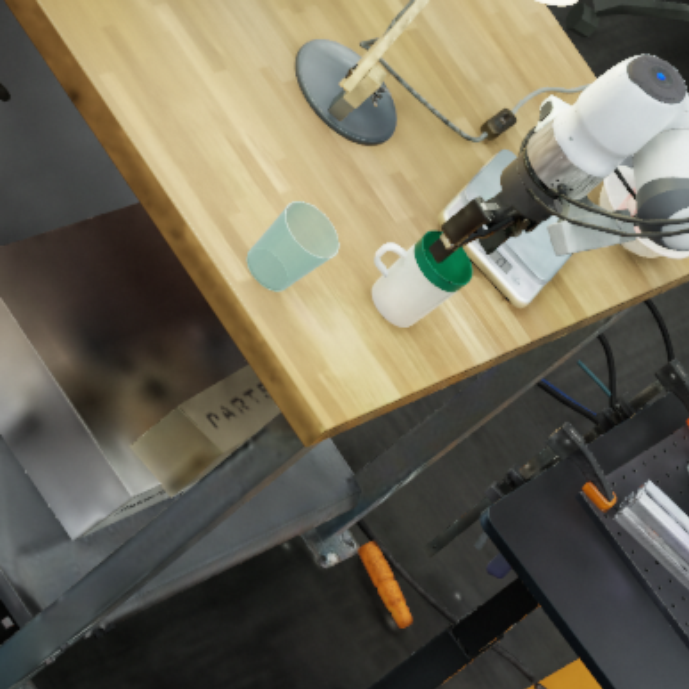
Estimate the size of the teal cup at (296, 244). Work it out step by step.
Real size ≈ 10.5 cm
Edges: (259, 282), (325, 216)
Size in pixels = √((325 - 259)² + (282 - 216)²) = 93 px
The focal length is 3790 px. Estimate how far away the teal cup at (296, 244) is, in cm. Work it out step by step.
Distance = focal length · real size / size in pixels = 3790 · 10.5 / 93 = 427.9 cm
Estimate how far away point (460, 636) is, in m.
4.550
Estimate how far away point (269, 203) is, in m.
4.296
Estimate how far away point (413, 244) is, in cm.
429.9
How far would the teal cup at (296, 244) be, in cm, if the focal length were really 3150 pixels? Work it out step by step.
Distance = focal length · real size / size in pixels = 3150 · 10.5 / 93 = 355.6 cm
